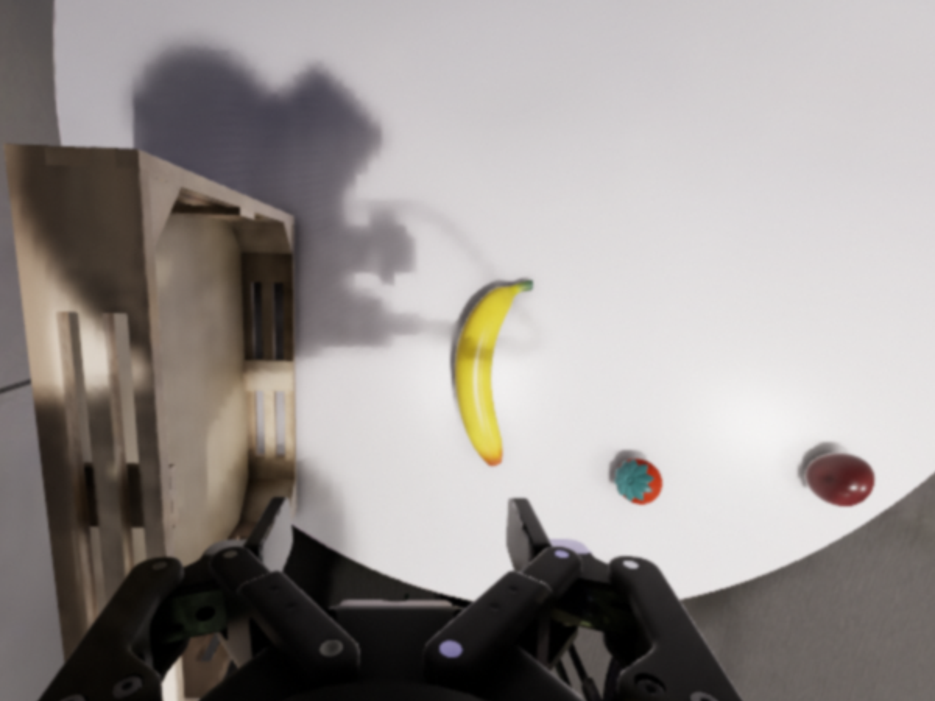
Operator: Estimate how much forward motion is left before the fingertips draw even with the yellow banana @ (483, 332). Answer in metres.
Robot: About 0.261 m.
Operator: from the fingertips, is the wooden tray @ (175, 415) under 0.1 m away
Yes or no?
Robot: no
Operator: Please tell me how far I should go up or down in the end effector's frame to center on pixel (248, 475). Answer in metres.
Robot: The up/down move of the end effector in its own frame that lines it up with pixel (248, 475) is 0.114 m down.
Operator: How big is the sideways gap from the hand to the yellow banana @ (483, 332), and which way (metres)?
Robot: 0.071 m to the right to line up with the yellow banana @ (483, 332).
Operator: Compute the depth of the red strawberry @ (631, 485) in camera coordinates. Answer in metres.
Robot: It's 0.490 m away.
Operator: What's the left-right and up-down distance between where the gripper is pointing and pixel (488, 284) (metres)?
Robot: The offset is 0.080 m to the right and 0.080 m up.
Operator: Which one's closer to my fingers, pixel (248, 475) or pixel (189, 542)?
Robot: Pixel (189, 542) — that one's closer.
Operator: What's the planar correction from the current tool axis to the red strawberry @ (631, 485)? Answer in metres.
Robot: The alignment correction needed for the red strawberry @ (631, 485) in the end effector's frame is 0.220 m to the right and 0.113 m down.
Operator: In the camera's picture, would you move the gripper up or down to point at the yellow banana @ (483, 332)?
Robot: Go up.
